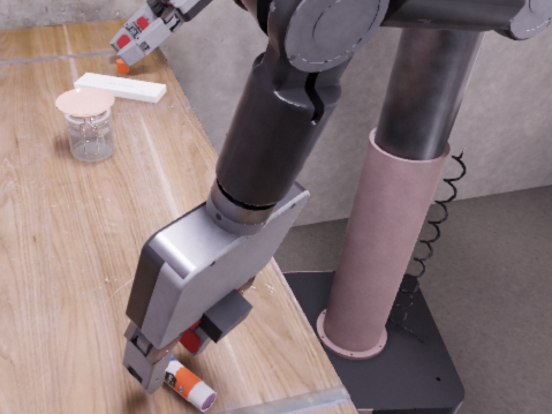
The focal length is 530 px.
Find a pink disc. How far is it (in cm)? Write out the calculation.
Location: (81, 107)
Edge pixels: (55, 102), (114, 102)
Size in the image = 114 − 55 = 59 px
Physical size ≈ 9.9 cm
Distance from the camera = focal length × physical size / size in the image = 530 × 9.9 / 59 = 88.9 cm
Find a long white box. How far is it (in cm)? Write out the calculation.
Location: (101, 81)
Edge pixels: (76, 80), (164, 94)
Size in the image = √((164 − 76)² + (94 − 80)²) = 89 px
Physical size ≈ 19.7 cm
Distance from the camera = focal length × physical size / size in the image = 530 × 19.7 / 89 = 117.3 cm
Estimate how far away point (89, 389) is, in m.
0.605
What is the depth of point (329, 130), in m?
1.916
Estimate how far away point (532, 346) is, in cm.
175.7
